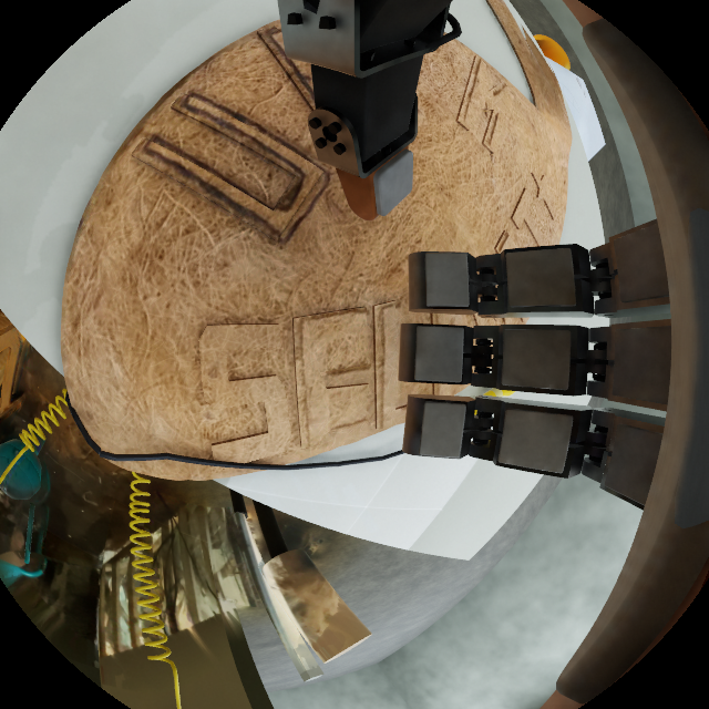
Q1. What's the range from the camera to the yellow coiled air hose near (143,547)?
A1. approx. 48.5 centimetres

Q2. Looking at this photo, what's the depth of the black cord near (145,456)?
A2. approx. 12.0 centimetres

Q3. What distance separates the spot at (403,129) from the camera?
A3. approx. 8.2 centimetres

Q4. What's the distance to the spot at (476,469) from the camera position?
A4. approx. 32.4 centimetres

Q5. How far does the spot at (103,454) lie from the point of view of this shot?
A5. approx. 10.0 centimetres

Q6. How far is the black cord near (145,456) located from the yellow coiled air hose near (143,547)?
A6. approx. 72.0 centimetres

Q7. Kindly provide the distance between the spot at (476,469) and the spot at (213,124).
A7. approx. 41.0 centimetres

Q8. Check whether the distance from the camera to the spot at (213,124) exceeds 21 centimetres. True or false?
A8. false

